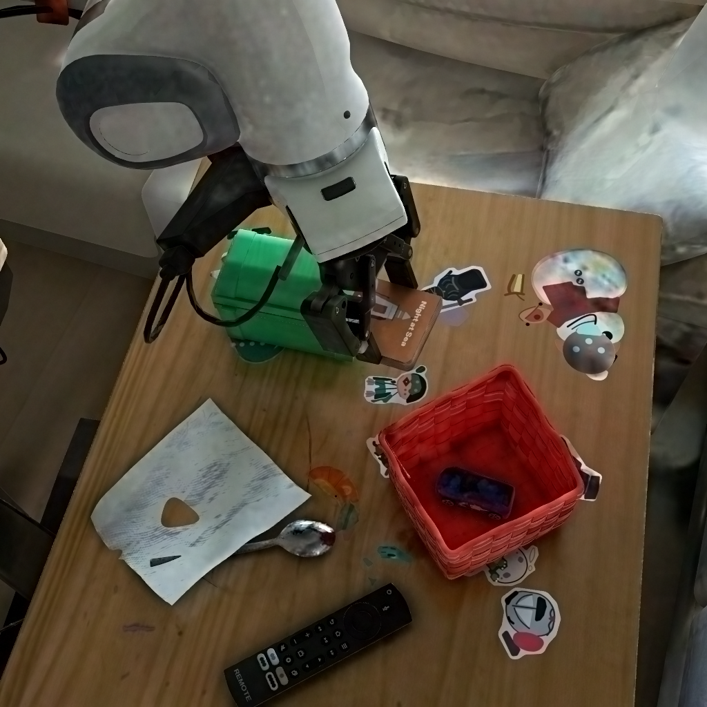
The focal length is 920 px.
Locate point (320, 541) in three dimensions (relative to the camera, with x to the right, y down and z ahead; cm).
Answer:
(-2.8, 16.2, 79.8)

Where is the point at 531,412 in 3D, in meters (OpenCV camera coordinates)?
(0.151, 0.050, 0.779)

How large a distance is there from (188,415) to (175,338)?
8.8cm

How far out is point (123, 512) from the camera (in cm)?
82.5

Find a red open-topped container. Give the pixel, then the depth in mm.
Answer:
(498, 433), 848 mm

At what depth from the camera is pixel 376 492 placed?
828 millimetres

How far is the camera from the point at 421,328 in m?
0.75

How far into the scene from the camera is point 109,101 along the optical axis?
0.53 metres

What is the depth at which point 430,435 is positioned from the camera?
818 millimetres

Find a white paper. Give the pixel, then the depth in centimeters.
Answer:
[124, 518], 82.3 centimeters

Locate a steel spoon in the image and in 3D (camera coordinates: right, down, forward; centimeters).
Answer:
(302, 533), at (-4.4, 15.5, 79.7)

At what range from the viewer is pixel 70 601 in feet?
2.59

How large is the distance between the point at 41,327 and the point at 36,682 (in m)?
1.41

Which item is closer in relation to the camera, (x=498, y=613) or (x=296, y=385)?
(x=498, y=613)

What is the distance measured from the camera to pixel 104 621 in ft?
2.56

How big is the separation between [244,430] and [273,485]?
2.58 inches

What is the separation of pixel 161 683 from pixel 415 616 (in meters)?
0.21

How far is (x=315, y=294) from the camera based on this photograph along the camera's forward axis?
0.67 metres

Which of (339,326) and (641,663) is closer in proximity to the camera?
(339,326)

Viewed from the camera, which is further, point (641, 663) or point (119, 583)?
point (641, 663)
